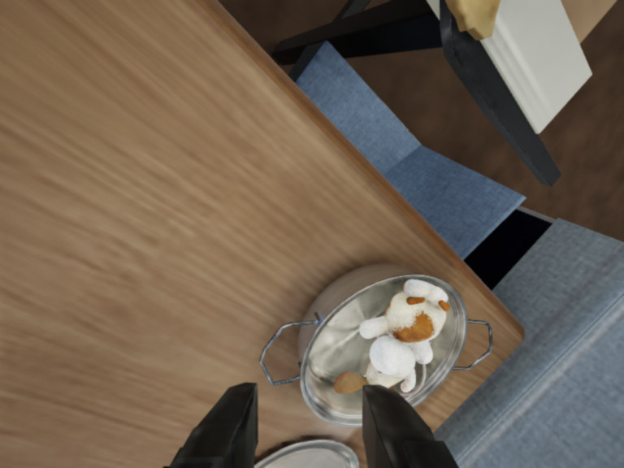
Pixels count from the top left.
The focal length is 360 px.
<question>alignment move for the white toy seen at [422, 322]?</question>
<answer>0.061m right and 0.015m up, then it's aligned.</answer>
<question>The white toy seen at [422, 322] is how far from the camera?</question>
<answer>Somewhere near 0.195m.</answer>
<question>what's the forward distance to point [530, 415] from the fingertips along the approach axis</question>
<answer>0.113m from the fingertips.</answer>
<question>In the wrist cam view, is point [530, 415] up or down from where the gripper points, and by how much?</question>
<answer>About 0.071m down.</answer>
<question>wrist cam: point [292, 122] above or below the jaws' center line, how far</question>
<answer>Looks like 0.116m up.</answer>
<question>Sideways and up-down adjustment to point the claw at point [499, 443]?</question>
<answer>Move 0.137m right and 0.094m down to align with point [499, 443].</answer>
<question>Horizontally speaking, is point [530, 415] right of the tool tip? True or false?</question>
<answer>true</answer>
